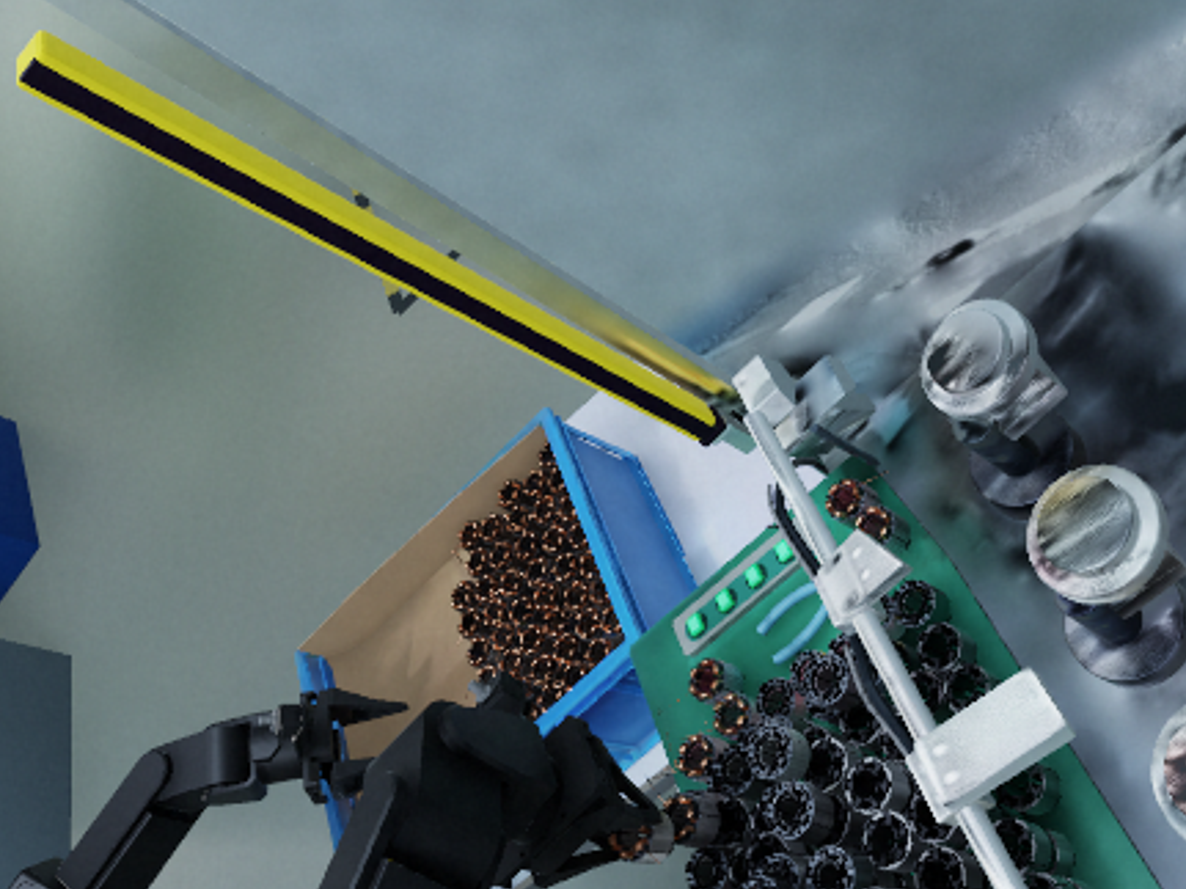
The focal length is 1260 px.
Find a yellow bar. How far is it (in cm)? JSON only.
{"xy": [405, 265], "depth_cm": 80.5}
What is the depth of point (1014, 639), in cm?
94.1
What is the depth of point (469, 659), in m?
1.460
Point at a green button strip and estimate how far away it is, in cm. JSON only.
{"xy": [777, 571], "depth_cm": 107.5}
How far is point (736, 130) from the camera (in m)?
0.844
